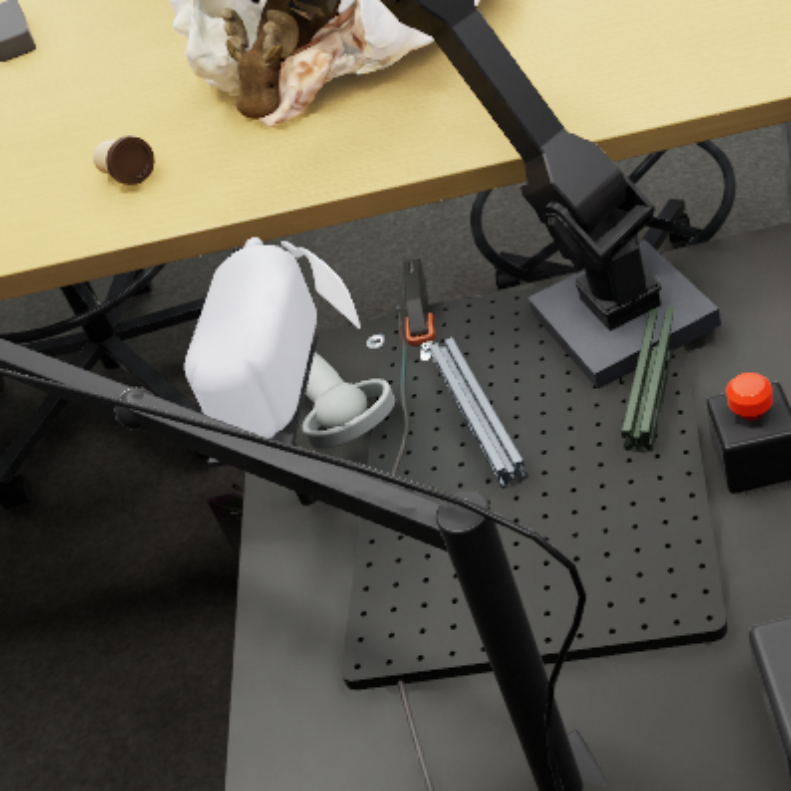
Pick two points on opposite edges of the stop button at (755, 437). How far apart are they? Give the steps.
Physical span ≈ 10.2 cm
Edges: (740, 374), (768, 486)
Span in pixels = √((768 - 740)² + (486 - 374)²) = 115 px
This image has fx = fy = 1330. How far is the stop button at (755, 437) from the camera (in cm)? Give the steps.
Depth = focal length × physical span / span in pixels = 1330 × 10.2 / 115 = 118.0 cm
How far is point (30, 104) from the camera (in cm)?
164.1
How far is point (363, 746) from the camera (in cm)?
100.4
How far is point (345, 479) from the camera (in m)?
0.83
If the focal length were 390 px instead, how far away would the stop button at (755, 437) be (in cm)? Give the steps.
Depth = focal length × physical span / span in pixels = 390 × 10.2 / 115 = 34.6 cm
